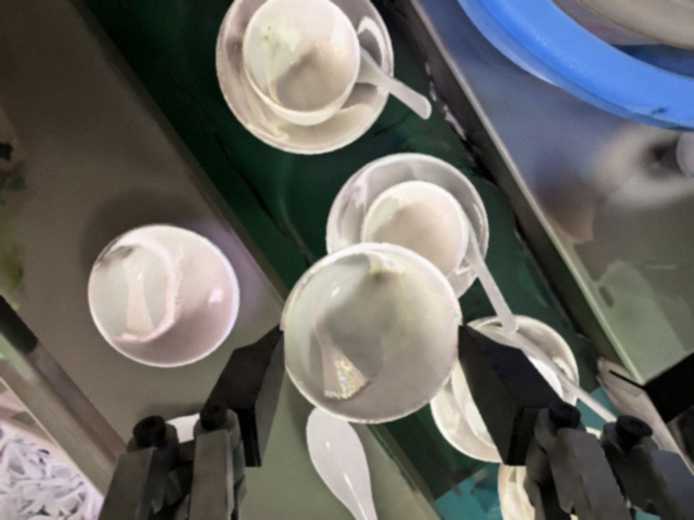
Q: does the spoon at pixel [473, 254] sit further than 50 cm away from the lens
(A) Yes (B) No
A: B
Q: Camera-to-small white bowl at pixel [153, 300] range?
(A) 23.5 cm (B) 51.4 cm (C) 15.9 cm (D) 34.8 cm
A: A
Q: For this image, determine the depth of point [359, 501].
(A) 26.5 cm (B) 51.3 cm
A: A
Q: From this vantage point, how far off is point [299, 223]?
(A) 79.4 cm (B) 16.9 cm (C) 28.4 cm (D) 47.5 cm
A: C
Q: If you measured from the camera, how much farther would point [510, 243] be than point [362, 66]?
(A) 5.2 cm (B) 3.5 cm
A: A
